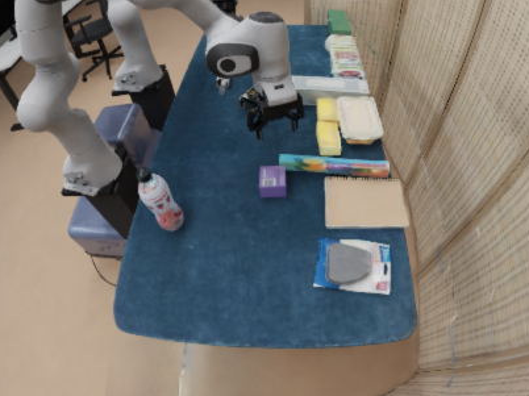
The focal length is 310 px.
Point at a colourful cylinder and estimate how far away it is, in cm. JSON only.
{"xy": [312, 163], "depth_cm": 80.8}
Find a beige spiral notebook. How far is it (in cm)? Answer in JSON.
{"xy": [380, 211], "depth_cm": 74.9}
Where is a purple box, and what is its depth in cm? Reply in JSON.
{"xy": [274, 180], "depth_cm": 77.1}
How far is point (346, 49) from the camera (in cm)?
109.7
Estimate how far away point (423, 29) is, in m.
1.145
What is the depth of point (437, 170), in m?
1.251
